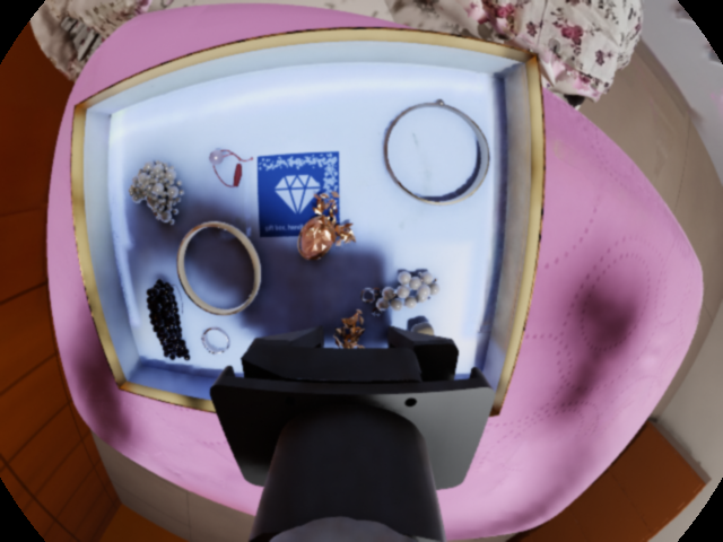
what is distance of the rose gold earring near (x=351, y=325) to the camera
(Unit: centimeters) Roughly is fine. about 18 cm
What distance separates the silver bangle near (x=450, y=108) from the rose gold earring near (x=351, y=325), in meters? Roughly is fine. about 0.15 m
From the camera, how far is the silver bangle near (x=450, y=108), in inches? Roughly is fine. about 6 in
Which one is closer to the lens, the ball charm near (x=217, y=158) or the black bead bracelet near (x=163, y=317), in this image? the ball charm
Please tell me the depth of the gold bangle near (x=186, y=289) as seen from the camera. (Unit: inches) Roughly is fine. about 7 in
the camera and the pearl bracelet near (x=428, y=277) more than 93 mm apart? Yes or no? yes
